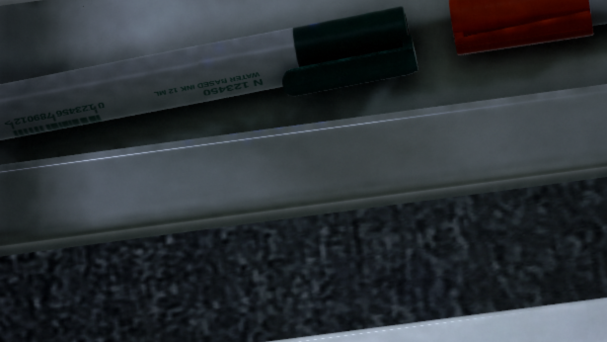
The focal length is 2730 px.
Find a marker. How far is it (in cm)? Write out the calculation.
Pixel: (257, 52)
Opposite edges: (141, 56), (151, 111)
Apparent size = √((151 − 141)² + (111 − 56)²) = 56 px
Actual size ≈ 1.7 cm
Distance = focal length × actual size / apparent size = 2730 × 1.7 / 56 = 82.9 cm
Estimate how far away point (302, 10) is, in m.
0.851
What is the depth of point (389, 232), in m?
1.504
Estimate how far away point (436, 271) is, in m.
1.498
